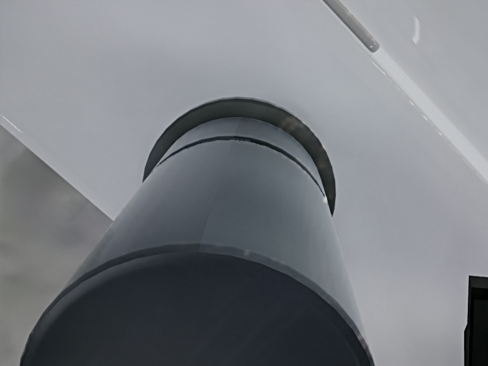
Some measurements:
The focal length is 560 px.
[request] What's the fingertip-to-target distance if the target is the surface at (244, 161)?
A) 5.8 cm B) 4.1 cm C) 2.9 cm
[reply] C
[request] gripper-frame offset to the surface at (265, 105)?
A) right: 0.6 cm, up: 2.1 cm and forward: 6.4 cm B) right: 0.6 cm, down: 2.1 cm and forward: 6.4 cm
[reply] A
